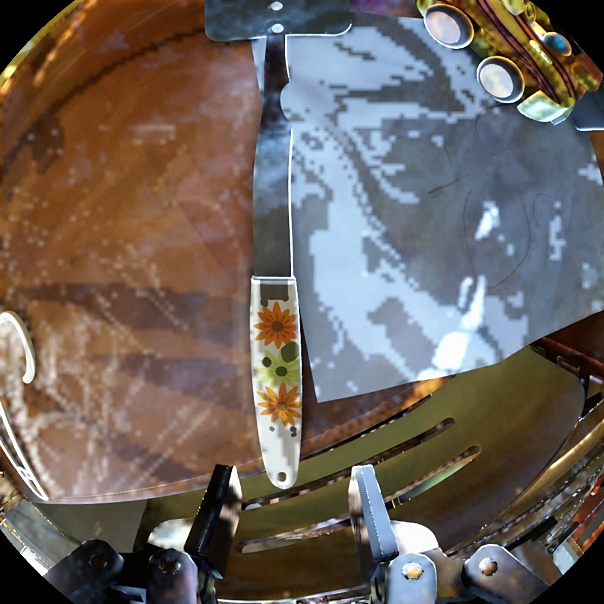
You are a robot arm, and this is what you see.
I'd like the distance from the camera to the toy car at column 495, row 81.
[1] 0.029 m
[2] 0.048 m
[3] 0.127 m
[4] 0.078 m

[4] 0.078 m

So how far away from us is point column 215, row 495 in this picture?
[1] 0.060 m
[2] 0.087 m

[1] 0.060 m

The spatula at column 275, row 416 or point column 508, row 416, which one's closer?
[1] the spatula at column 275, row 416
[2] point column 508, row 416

[1] the spatula at column 275, row 416

